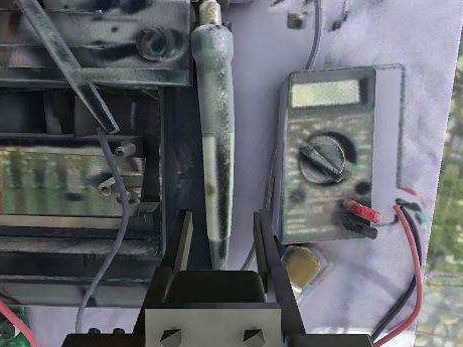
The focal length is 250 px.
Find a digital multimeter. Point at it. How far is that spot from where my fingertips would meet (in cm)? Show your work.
Where the fingertips would meet: at (222, 221), depth ≈ 15.1 cm
Digital multimeter: at (307, 211), depth ≈ 19.2 cm
Ahead = object depth − fingertip depth = 19.2 − 15.1 = 4.1 cm
Right of the fingertips ≈ 6.5 cm
Down from the fingertips ≈ 0.5 cm
Total distance = √(ahead² + right² + down²) = √(4.1² + 6.5² + 0.5²) = 7.7 cm
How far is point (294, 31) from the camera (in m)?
0.213
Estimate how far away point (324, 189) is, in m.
0.190
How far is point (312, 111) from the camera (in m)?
0.186
